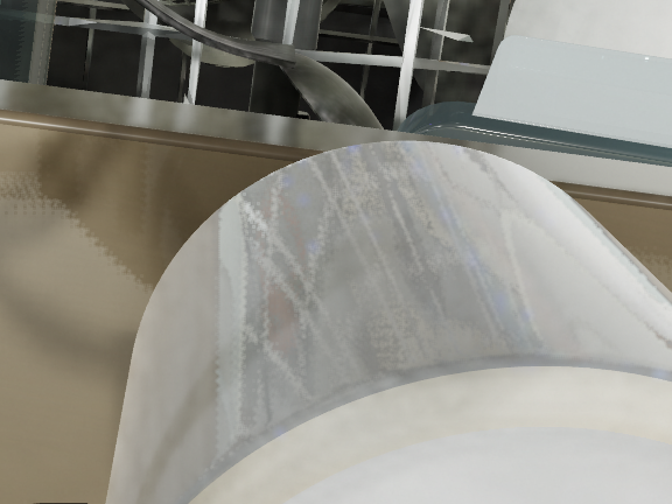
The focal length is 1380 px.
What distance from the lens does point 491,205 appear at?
6.62 inches

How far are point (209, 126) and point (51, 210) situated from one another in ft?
0.12

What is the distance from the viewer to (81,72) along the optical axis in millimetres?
999

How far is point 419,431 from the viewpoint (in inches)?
4.48

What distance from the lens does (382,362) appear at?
119 millimetres

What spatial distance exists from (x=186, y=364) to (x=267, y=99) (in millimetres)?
418

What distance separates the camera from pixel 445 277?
0.14 metres

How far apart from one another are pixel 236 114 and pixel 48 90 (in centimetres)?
3.9

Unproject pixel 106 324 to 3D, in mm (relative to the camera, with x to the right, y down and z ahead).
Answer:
(-44, 14, 262)

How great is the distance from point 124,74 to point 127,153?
2.511ft

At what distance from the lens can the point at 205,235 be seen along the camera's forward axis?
0.20 meters

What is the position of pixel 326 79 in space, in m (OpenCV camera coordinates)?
(-0.004, -0.063, 0.518)

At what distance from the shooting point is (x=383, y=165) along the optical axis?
0.19 metres

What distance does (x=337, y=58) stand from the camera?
54.7 centimetres

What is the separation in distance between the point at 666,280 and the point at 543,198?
0.10 meters

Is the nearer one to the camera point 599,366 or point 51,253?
point 599,366

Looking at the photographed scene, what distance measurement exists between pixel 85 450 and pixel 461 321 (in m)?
0.16

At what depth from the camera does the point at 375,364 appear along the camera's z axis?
11.9 cm

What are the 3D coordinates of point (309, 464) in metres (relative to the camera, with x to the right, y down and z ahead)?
(-0.002, 0.018, 0.114)
